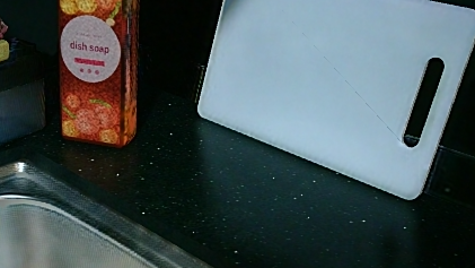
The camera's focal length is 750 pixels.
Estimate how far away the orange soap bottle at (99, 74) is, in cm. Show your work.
Real size ~ 9.5 cm
Edges: (60, 74), (137, 74)
Size in pixels = 137 - 60 = 77 px
Distance from the camera = focal length * real size / size in pixels = 750 * 9.5 / 77 = 92.5 cm
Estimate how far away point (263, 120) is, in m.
0.966
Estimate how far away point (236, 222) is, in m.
0.790
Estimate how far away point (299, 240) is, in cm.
76.0
